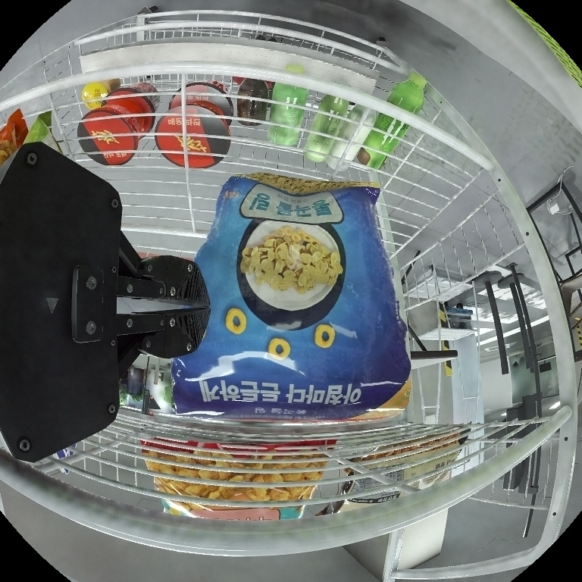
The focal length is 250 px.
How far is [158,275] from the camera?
0.113m

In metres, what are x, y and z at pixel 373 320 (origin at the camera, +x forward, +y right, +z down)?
(0.241, 0.082, 0.030)

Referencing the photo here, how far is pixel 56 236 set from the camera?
0.043 metres

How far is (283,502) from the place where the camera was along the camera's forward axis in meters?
0.075

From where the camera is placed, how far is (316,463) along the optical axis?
0.187 meters

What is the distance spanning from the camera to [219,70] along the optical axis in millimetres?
138

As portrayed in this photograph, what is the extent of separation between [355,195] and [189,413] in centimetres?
29.9

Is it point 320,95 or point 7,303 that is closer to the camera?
point 7,303

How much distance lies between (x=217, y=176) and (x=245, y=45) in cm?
77.3

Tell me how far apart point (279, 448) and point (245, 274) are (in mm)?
158

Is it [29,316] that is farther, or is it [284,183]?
[284,183]

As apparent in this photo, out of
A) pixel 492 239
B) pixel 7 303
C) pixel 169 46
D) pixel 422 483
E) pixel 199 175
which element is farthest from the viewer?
pixel 492 239

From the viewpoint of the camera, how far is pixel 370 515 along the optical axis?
54mm

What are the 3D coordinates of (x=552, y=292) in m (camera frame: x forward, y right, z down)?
(0.137, 0.232, 0.002)

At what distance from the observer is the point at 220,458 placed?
133 millimetres

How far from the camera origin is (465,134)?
0.235m

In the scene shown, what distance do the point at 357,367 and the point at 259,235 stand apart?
0.159 metres
